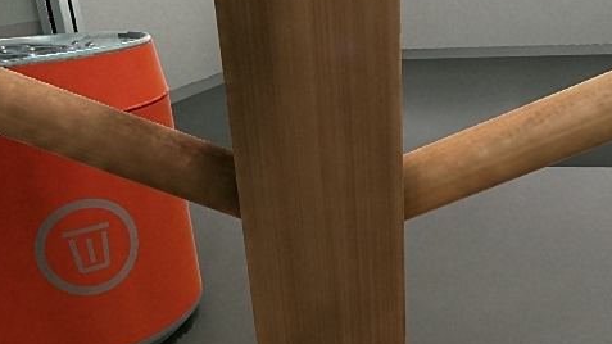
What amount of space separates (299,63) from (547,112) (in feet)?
0.12

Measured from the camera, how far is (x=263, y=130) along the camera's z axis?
0.320 feet

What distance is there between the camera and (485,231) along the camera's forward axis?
64.3 cm

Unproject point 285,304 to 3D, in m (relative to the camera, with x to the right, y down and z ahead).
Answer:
(-0.003, 0.021, 0.107)

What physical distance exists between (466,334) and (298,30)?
0.42m

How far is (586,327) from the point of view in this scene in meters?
0.46

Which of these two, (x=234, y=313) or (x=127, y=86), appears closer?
(x=127, y=86)

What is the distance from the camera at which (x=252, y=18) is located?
92 mm

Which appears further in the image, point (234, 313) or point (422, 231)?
point (422, 231)

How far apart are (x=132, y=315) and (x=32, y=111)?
14.96 inches

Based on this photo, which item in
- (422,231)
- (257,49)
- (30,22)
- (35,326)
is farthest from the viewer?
(30,22)

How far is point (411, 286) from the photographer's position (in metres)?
0.55

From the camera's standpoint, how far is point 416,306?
1.694ft

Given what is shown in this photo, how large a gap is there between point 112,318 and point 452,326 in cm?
23.5

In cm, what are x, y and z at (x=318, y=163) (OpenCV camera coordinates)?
(0.2, -0.1, 9.8)

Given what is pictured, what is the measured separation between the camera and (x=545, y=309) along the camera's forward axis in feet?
1.60

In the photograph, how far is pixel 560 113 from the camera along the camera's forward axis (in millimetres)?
100
